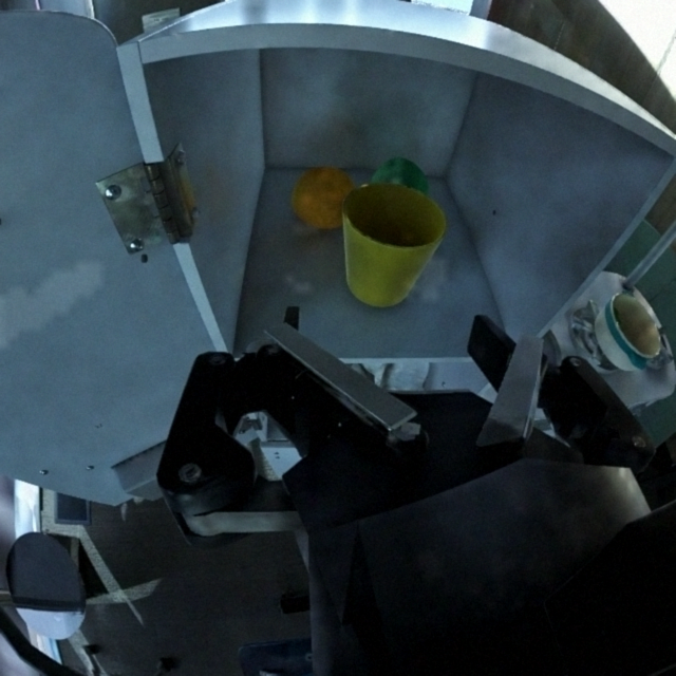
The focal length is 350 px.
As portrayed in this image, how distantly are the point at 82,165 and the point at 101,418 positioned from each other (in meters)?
0.21

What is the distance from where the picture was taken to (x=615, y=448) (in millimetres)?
75

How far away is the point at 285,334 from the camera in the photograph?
0.11 m

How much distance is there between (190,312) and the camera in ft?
0.68

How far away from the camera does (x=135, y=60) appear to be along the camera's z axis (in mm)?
77

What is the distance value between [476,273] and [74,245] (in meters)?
0.33

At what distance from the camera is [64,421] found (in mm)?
205

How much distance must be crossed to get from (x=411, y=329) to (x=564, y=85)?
0.722 feet

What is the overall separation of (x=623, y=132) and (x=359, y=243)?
0.628 feet

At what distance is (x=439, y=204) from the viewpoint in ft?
1.26

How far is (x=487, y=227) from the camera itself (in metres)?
0.32

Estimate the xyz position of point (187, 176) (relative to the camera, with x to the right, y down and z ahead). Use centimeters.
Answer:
(-7.0, -7.5, 14.0)

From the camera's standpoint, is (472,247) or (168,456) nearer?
(168,456)

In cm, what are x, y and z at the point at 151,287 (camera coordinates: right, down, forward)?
(-10.3, -2.8, 17.2)

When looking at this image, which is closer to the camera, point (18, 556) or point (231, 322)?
point (231, 322)

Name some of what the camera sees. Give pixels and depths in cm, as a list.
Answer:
- yellow cup [374,245]: 22.0 cm
- toy fruit [321,205]: 29.8 cm
- round container [634,350]: 39.3 cm

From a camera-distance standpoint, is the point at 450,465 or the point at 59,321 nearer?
the point at 450,465

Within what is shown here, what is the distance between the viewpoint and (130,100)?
8.9 cm
